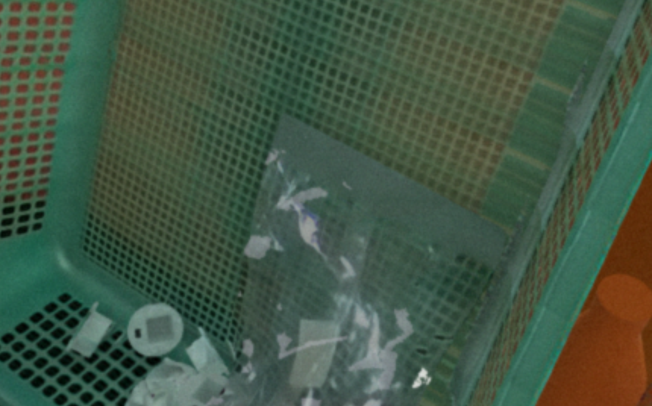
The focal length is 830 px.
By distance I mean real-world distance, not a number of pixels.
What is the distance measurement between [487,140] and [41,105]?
0.966ft

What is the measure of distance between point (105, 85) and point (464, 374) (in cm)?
30.3

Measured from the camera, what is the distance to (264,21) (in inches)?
19.19

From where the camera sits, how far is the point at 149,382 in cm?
51.7

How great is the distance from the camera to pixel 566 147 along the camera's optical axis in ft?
1.350

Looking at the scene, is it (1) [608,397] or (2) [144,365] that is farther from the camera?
(2) [144,365]

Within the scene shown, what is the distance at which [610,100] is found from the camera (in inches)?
13.54

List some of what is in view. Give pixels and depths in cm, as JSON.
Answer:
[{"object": "white housing", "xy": [163, 331], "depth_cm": 58.1}]

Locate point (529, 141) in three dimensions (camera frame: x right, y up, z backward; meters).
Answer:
(0.106, 0.032, -0.426)

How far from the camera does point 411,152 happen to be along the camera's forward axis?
46.1 cm

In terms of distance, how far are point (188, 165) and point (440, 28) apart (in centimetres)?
19.9

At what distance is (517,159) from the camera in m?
0.432

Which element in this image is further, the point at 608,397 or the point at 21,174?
the point at 21,174

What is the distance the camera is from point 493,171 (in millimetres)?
440

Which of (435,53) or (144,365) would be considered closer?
(435,53)

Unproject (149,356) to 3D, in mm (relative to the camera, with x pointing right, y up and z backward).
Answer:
(-119, -103, -569)

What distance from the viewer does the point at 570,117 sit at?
16.18 inches

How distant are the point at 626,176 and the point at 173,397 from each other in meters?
0.337
